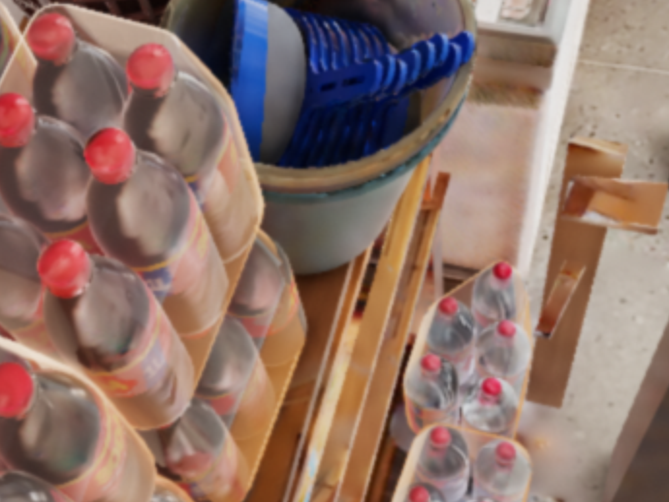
In camera coordinates, the wrapped cola bottle packs at (140, 134) has a depth of 69.3 centimetres.
From the viewpoint of this photo, the spot at pixel (662, 415) is 131.3 centimetres away.
The cola pack at (2, 446) appears at a camera distance of 61.7 centimetres.
The depth of the spot at pixel (111, 163) is 68.3 centimetres.
From where the picture was taken, the spot at pixel (138, 326) is about 71.3 centimetres away.
Of the spot at pixel (454, 150) and the spot at pixel (136, 322), the one nearer the lens is the spot at pixel (136, 322).
Given the spot at pixel (381, 0) and the spot at pixel (338, 177), the farther one from the lens is the spot at pixel (381, 0).
